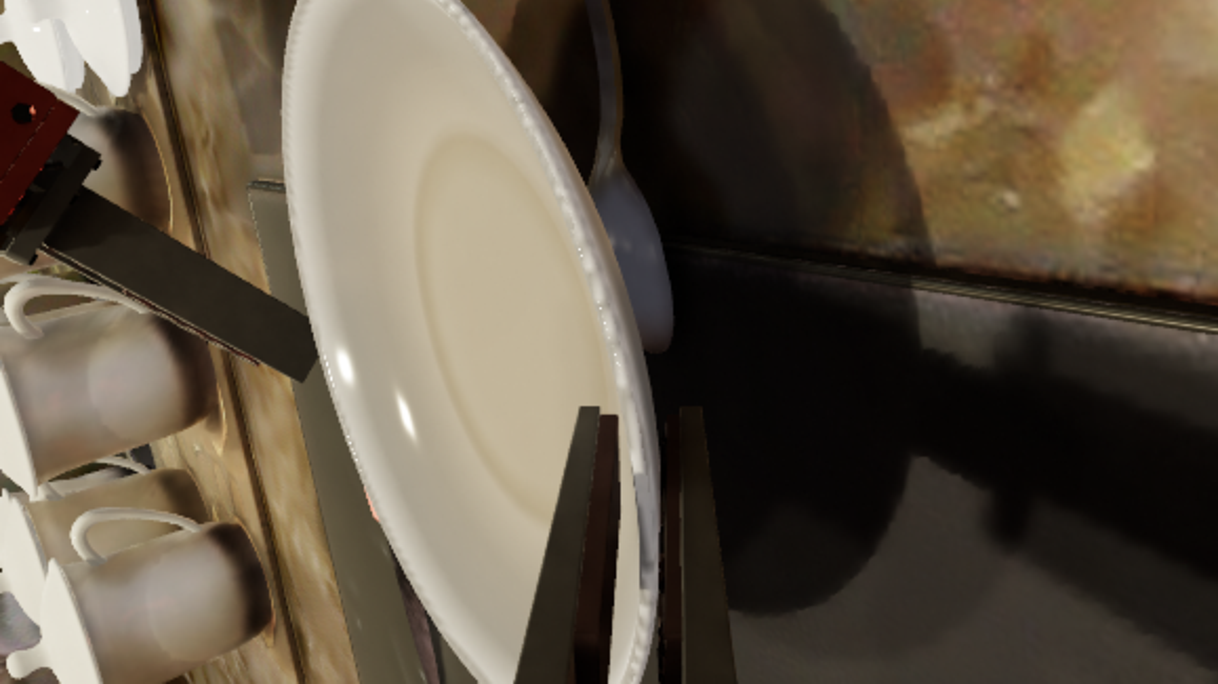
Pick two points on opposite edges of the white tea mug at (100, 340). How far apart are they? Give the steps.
Real span ≈ 9.3 cm
Endpoints: (83, 282), (132, 447)
Span in pixels = √((132 − 83)² + (447 − 282)²) = 172 px
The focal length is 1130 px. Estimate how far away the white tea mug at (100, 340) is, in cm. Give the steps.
Distance from the camera = focal length × real span ÷ span in pixels = 1130 × 9.3 ÷ 172 = 61.1 cm
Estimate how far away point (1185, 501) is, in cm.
16.5
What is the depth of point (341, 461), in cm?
48.5
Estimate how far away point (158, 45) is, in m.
0.569
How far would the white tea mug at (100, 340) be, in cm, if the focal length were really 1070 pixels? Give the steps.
Distance from the camera = focal length × real span ÷ span in pixels = 1070 × 9.3 ÷ 172 = 57.9 cm
